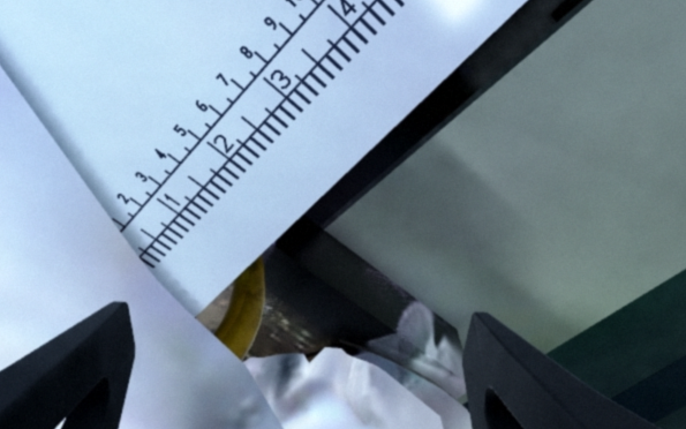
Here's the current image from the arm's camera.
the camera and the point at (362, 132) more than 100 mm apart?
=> Yes.
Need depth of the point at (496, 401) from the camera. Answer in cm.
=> 10.4 cm.
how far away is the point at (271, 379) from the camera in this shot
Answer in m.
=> 0.416 m.
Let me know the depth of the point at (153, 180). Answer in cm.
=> 16.1 cm.
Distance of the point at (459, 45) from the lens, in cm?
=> 14.4 cm.
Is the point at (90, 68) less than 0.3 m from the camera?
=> Yes.
